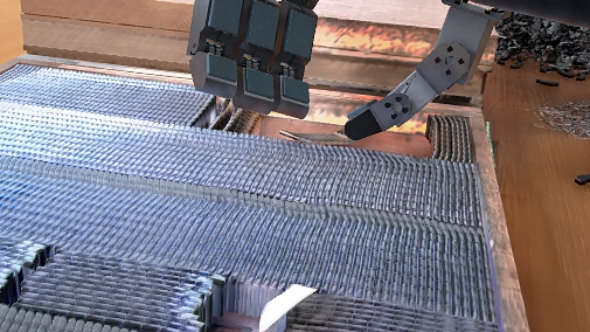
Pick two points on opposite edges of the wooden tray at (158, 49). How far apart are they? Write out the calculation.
Actual size ~ 2.6 cm
Opposite edges: (103, 59), (107, 29)
Size in pixels = sqrt((107 - 103)**2 + (59 - 29)**2) = 30 px
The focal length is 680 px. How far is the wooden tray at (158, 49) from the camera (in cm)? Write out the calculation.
Distance from the camera = focal length * actual size / size in pixels = 680 * 2.6 / 30 = 58.9 cm
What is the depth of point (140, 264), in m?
0.315
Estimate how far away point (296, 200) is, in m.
0.380
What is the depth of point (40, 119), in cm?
46.7
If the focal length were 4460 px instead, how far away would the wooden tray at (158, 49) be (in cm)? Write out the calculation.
Distance from the camera = focal length * actual size / size in pixels = 4460 * 2.6 / 30 = 386.5 cm
